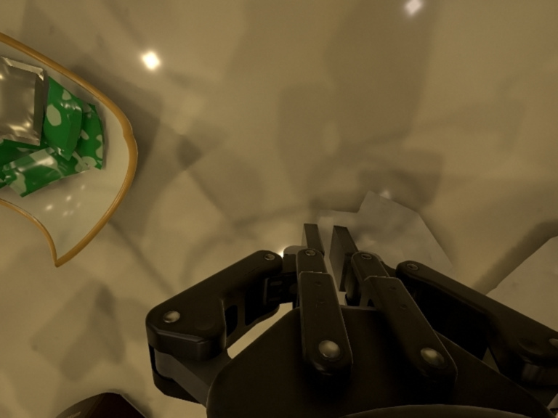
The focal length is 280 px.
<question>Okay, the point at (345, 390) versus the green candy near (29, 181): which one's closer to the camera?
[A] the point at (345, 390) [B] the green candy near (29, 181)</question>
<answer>A</answer>
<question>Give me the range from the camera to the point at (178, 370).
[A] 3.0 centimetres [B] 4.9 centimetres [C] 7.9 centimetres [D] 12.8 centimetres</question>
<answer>C</answer>
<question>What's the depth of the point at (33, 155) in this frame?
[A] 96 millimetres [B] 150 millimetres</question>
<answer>B</answer>
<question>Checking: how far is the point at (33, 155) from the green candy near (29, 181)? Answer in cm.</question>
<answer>1.5 centimetres</answer>
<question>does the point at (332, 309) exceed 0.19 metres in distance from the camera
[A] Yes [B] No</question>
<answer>B</answer>
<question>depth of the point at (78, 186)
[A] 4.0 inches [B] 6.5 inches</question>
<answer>B</answer>
